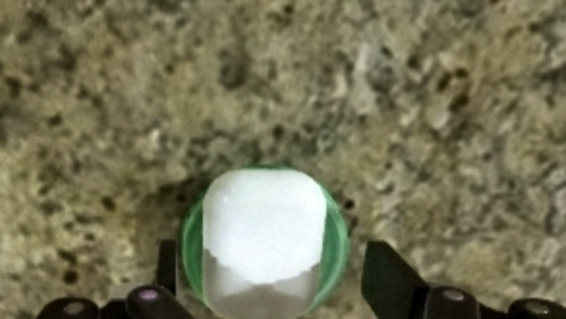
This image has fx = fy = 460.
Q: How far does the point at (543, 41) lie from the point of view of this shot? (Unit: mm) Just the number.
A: 203
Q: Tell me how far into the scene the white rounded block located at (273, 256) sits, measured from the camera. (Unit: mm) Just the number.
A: 161
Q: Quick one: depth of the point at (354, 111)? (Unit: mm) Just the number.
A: 195
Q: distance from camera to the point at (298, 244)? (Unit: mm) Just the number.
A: 162
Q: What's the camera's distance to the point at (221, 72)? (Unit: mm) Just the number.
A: 181
